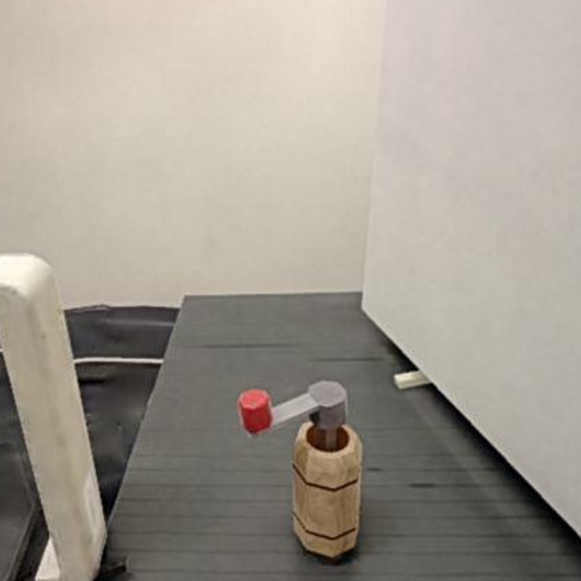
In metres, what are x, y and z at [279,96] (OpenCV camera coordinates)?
(-0.026, -0.402, 1.003)

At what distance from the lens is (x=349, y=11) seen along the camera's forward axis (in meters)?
0.958

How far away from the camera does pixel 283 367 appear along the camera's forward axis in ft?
1.937

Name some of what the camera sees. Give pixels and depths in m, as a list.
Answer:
- crank (322, 394): 0.332 m
- grinder (315, 519): 0.354 m

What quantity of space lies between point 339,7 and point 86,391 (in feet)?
2.815

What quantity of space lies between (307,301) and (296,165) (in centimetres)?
43.3

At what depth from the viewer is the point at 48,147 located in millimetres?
976

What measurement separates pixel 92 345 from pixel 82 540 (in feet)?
2.208

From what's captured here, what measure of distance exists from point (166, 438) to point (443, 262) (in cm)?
30.6

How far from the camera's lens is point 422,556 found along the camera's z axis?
0.384 m

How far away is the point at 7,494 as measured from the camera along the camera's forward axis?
387mm

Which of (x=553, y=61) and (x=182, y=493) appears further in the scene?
(x=182, y=493)

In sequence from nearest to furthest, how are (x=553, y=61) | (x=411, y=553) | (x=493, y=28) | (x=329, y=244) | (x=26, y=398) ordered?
(x=26, y=398), (x=553, y=61), (x=493, y=28), (x=411, y=553), (x=329, y=244)

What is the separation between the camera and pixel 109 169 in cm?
101.2

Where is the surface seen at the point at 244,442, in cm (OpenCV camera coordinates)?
(-4.6, 14.2, 48.1)

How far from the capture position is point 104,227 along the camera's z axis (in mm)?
1061

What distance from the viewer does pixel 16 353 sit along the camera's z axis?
26.7 centimetres

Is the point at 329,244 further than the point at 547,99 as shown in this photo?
Yes
